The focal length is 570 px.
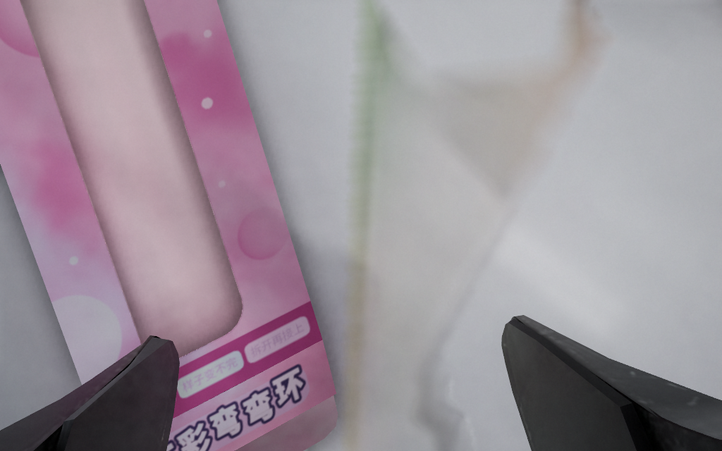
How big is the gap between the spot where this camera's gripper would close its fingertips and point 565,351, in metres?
0.055

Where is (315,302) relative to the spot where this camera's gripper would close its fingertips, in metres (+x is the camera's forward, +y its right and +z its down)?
(0.063, -0.011, 0.003)

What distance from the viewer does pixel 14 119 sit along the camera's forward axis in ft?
0.562

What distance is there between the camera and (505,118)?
0.697ft

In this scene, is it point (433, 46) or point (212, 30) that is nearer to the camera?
point (212, 30)

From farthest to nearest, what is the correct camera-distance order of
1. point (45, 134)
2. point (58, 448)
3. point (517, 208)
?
point (517, 208) > point (45, 134) > point (58, 448)

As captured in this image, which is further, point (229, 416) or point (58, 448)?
point (229, 416)

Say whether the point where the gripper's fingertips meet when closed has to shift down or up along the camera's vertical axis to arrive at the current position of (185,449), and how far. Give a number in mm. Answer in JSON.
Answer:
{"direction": "down", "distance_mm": 48}

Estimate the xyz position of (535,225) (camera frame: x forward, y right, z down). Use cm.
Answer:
(21.6, 6.6, 0.0)

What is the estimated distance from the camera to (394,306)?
21.0cm

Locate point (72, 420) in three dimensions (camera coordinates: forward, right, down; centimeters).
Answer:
(9.1, -4.6, 3.1)

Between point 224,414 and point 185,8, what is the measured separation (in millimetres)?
129

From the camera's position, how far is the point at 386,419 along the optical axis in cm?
21.2

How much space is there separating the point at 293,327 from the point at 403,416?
0.060 meters

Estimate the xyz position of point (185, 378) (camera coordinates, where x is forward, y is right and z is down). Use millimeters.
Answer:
(181, -56, 49)

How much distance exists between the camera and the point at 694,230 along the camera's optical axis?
224 mm

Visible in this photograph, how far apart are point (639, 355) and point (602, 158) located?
79mm

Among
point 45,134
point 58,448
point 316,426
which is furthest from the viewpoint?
point 316,426

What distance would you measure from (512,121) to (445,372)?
0.097m

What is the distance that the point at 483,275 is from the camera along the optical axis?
0.703 ft

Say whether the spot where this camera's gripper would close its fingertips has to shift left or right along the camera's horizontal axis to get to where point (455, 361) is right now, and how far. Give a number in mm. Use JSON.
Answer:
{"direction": "right", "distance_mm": 41}

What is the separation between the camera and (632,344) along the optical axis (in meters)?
0.223

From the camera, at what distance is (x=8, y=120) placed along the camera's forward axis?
17.1 cm

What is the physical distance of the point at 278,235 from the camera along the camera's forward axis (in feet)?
0.601

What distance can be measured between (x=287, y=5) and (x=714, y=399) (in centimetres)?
17.3

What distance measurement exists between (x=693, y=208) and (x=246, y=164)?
173mm

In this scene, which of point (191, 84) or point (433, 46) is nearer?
point (191, 84)
